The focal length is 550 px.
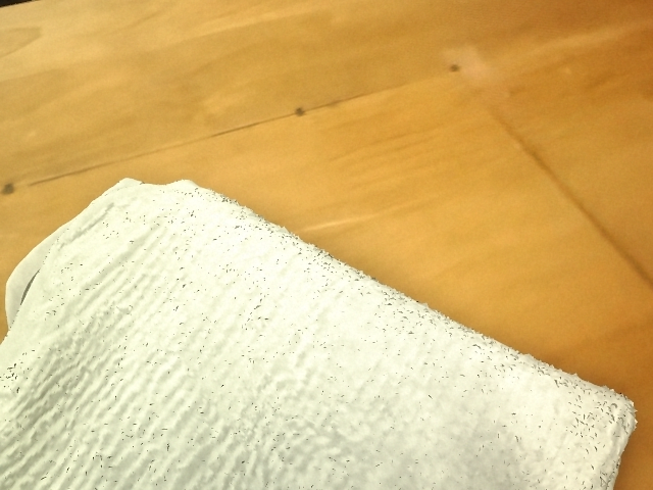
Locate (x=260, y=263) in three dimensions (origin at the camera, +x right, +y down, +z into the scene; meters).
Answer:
(-0.023, 0.007, 0.196)

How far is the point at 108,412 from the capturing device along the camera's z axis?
170 mm

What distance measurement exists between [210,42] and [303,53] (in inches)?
2.05

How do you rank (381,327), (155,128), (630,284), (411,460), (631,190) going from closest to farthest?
1. (411,460)
2. (381,327)
3. (630,284)
4. (631,190)
5. (155,128)

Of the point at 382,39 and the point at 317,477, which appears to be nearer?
the point at 317,477

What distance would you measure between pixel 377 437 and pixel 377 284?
52 millimetres

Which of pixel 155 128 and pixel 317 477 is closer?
pixel 317 477

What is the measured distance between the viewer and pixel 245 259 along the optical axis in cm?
19.7

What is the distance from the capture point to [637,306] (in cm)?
20.4

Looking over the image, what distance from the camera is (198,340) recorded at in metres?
0.18

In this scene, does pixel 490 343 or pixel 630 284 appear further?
pixel 630 284

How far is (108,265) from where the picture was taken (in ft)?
0.62

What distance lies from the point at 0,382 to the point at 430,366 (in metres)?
0.13

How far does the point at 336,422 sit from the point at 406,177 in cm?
11.7

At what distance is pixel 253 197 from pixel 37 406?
113 mm

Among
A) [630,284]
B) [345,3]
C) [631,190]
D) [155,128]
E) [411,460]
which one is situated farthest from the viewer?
[345,3]

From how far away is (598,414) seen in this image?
0.16 meters

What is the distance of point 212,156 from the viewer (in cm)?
24.9

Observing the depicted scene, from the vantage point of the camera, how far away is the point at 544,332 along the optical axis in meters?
0.20

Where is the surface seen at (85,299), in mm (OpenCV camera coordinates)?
(-80, 18, 182)

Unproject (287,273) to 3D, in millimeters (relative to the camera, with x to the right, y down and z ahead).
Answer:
(-14, 10, 192)

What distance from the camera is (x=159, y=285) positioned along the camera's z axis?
194mm

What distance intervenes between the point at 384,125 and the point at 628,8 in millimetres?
177
